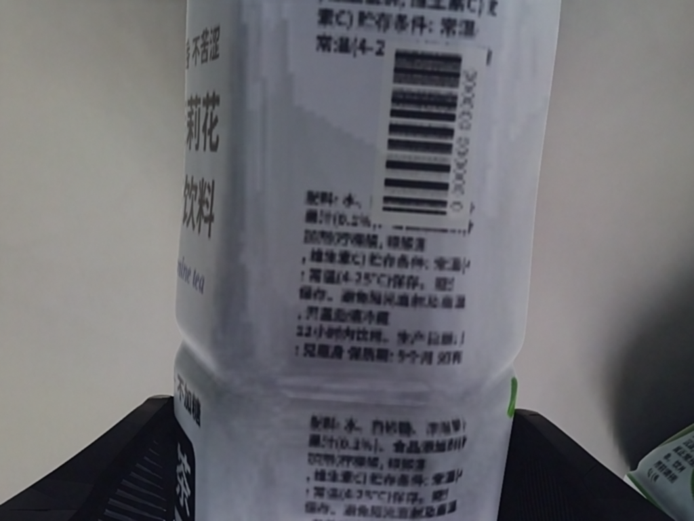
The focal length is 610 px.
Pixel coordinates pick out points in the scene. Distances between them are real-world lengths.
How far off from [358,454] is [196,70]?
6.5 cm

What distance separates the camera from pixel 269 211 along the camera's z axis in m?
0.084

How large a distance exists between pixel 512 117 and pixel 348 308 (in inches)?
1.41

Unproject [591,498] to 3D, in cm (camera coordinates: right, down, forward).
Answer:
(3.5, 3.4, 8.7)

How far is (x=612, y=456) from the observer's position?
8.21 inches

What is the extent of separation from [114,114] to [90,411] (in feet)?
0.324

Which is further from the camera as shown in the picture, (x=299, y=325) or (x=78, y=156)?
(x=78, y=156)

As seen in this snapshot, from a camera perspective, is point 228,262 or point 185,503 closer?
point 228,262

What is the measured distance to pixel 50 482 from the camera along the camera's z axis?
85 millimetres

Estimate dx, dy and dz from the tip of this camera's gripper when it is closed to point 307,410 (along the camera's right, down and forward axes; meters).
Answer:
(-0.004, -0.015, -0.035)

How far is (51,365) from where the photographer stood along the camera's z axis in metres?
0.204

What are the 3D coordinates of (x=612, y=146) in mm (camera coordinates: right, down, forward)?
(83, -36, 192)

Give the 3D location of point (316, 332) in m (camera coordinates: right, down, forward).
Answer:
(-0.004, 0.010, 0.085)

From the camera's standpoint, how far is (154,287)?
20.0 cm

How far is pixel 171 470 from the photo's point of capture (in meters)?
0.111

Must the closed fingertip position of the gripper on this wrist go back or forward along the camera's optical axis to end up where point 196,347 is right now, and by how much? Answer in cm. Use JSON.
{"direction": "back", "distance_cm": 2.4}

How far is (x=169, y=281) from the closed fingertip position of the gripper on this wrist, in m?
0.100

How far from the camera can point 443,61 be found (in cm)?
8.0

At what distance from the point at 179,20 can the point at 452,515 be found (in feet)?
0.528

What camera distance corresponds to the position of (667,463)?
0.175 m

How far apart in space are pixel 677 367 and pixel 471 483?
0.142 metres

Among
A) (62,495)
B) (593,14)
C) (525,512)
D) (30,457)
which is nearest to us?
(62,495)

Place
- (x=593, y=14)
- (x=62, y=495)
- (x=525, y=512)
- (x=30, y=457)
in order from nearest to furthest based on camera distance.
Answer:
(x=62, y=495) → (x=525, y=512) → (x=593, y=14) → (x=30, y=457)

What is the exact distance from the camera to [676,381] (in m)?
0.204

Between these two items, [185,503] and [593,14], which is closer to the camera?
[185,503]

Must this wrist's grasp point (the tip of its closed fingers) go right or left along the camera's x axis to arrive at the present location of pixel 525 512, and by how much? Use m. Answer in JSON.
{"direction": "right", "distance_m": 0.032}

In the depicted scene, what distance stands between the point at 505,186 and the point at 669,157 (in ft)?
0.433
